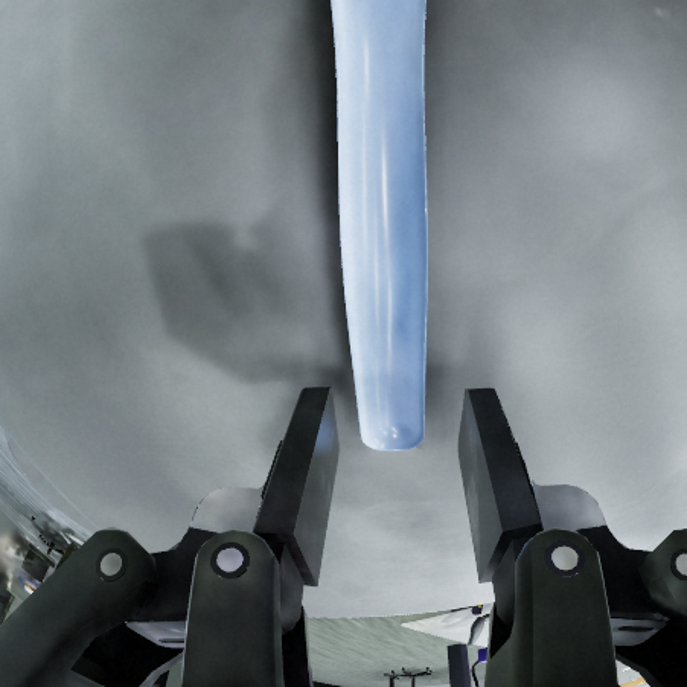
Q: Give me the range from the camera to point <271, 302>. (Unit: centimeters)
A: 8.1
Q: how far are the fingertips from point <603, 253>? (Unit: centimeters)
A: 6.0
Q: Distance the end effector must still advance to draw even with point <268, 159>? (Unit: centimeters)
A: 0.7
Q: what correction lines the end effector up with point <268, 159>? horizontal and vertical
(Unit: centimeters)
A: left by 2.5, up by 5.7
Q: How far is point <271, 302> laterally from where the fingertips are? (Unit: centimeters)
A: left by 2.8
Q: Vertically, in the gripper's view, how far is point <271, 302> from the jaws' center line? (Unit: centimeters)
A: up by 2.6
